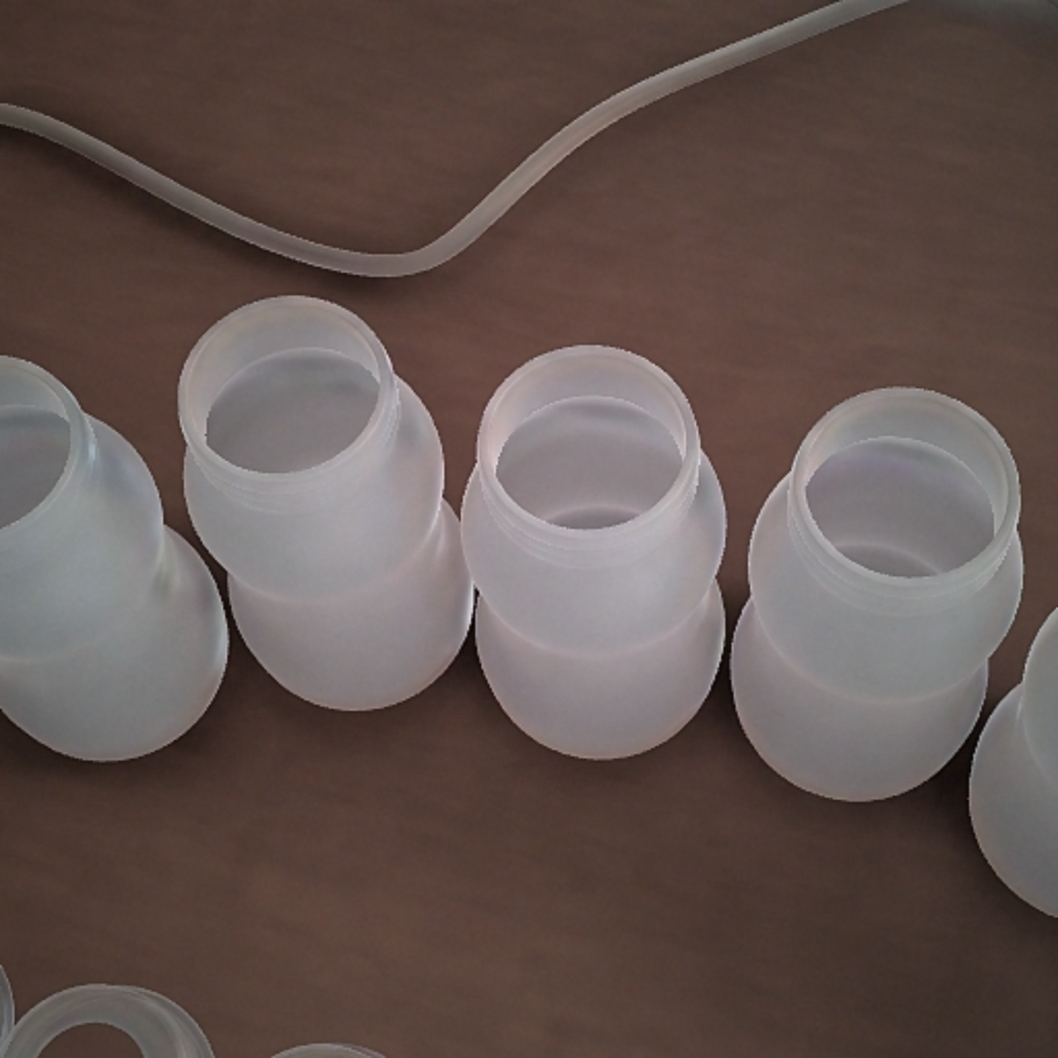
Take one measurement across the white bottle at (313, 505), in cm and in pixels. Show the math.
True size ≈ 4.7 cm
Edge pixels: (198, 533), (443, 474)
Apparent size = √((443 - 198)² + (533 - 474)²) = 252 px
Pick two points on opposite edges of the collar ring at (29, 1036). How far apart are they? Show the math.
True size ≈ 3.5 cm
Edge pixels: (19, 1020), (193, 1020)
Apparent size = 193 - 19 = 174 px
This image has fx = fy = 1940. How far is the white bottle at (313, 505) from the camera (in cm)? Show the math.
Distance from the camera = focal length · true size / apparent size = 1940 · 4.7 / 252 = 36.2 cm
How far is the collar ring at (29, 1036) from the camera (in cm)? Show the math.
Distance from the camera = focal length · true size / apparent size = 1940 · 3.5 / 174 = 39.0 cm
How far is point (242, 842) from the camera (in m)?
0.414
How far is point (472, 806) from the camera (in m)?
0.414
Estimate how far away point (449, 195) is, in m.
0.480
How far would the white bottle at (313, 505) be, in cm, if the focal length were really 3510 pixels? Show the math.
Distance from the camera = focal length · true size / apparent size = 3510 · 4.7 / 252 = 65.5 cm
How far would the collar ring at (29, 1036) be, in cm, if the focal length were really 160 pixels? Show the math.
Distance from the camera = focal length · true size / apparent size = 160 · 3.5 / 174 = 3.2 cm
